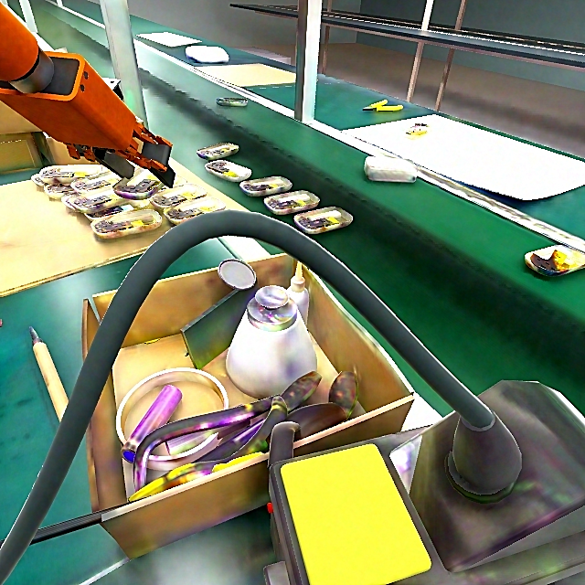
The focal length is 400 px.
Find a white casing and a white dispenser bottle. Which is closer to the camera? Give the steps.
White casing: pixel (388, 169), depth ≈ 72.3 cm
White dispenser bottle: pixel (271, 360), depth ≈ 31.8 cm
Depths: 31.8 < 72.3
Closer to the camera: white dispenser bottle
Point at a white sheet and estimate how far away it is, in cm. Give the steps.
Position in the image: (460, 148)
Opposite edges: (374, 125), (572, 188)
Apparent span = √((572 - 374)² + (188 - 125)²) = 208 px
Real span ≈ 46.6 cm
Distance from the camera = focal length × real span / apparent span = 400 × 46.6 / 208 = 89.6 cm
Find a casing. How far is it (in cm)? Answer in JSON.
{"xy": [145, 185], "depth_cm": 48.8}
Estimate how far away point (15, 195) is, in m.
0.605
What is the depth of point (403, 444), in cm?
18.9
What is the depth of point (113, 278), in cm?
46.2
